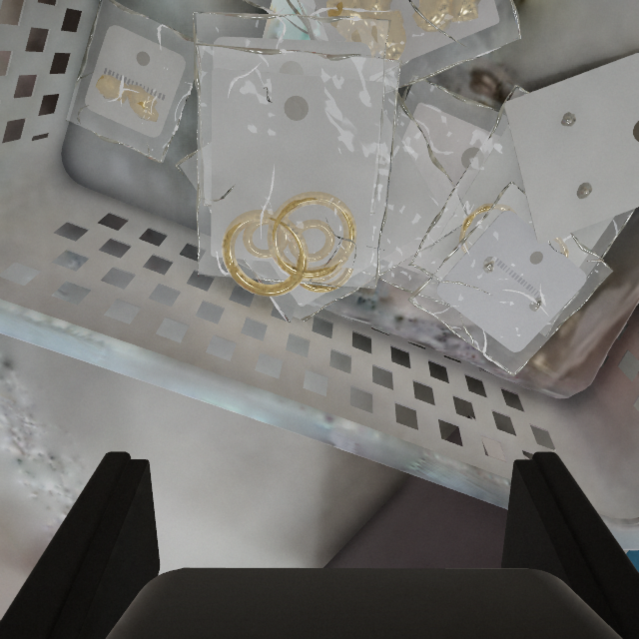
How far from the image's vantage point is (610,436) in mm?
234

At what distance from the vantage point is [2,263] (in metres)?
0.195

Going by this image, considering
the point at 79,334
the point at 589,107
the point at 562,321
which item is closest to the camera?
the point at 79,334

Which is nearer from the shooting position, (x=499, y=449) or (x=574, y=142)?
(x=574, y=142)

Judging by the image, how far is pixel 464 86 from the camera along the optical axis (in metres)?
0.211

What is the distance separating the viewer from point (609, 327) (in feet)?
0.782

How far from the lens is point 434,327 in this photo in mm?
237

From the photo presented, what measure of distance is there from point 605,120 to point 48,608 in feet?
0.634

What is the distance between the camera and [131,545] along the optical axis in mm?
103

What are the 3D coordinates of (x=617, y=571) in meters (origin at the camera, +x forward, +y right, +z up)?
(0.089, 0.037, -0.032)

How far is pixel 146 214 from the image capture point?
0.243 metres

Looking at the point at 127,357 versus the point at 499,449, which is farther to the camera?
the point at 499,449

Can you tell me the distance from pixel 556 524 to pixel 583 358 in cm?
15.4

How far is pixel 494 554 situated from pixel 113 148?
0.178m

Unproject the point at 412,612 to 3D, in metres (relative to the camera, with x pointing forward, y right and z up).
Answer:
(0.031, 0.004, -0.013)

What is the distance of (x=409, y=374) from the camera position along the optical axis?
22.9cm

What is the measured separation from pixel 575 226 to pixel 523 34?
5.8cm
